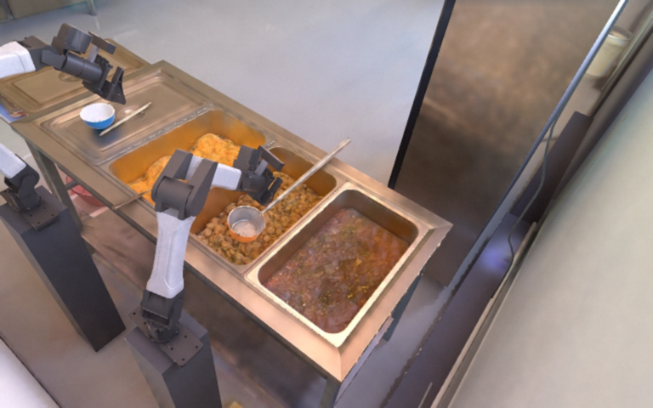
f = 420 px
[request] Depth of point <86, 155> from the viewer (cm)? No need to be exact.
[reply] approximately 143 cm
[request] How distant is point <372, 121> from the steel tray near <324, 214> (cm)? No need to be exact.
[reply] approximately 184 cm
[request] Distance of the steel lid near <82, 139> from the lens (cm)? No need to be exact.
[reply] approximately 150 cm
[request] Please report the distance between the lens and the steel tray near <324, 214>. Answer in cm. No need to be exact.
[reply] approximately 143 cm
[request] I need to know which is nearer the camera, point <570, 2> or the large metal ladle near <247, 223>.
[reply] point <570, 2>
[request] How much distance separates the camera from point <542, 303> (cm)? No need to be exact.
[reply] approximately 92 cm
[request] Is point <239, 184> farther from the camera than point <44, 190>, or is it the other way around?
[reply] point <44, 190>
[request] Which is nearer in depth, point <372, 121> or point <548, 291>?
[reply] point <548, 291>
